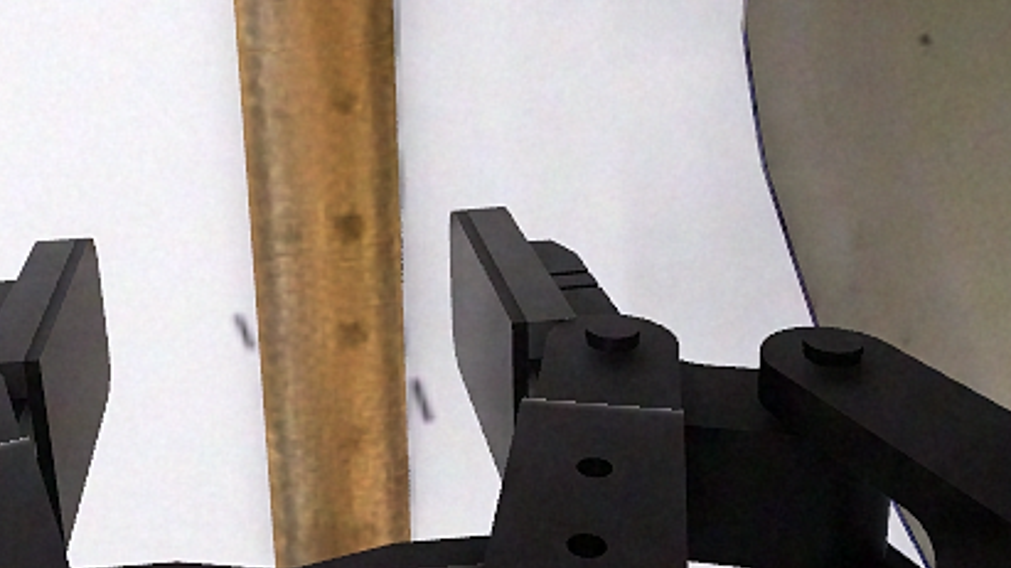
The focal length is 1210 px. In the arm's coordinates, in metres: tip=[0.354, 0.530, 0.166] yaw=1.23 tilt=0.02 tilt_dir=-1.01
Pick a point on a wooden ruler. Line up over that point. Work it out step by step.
Wooden ruler: pixel (306, 94)
Where the gripper would land: (274, 112)
Error right in the image ≈ 0.007 m
Error up in the image ≈ 0.004 m
Image right, in the arm's axes = (cos(yaw), sin(yaw)) = (cos(1.23), sin(1.23)) = (0.334, 0.942)
Image up, in the arm's axes = (-sin(yaw), cos(yaw)) = (-0.942, 0.334)
Move = error right × image right + error up × image up = 0.007 × (0.334, 0.942) + 0.004 × (-0.942, 0.334) = (-0.001, 0.008) m
Goal = tip + move = (0.354, 0.530) + (-0.001, 0.008) = (0.353, 0.538) m
Length of the move = √((-0.001)² + 0.008²) = 0.008 m
Already lined up (within 0.02 m)? 0.008 < 0.02, so yes
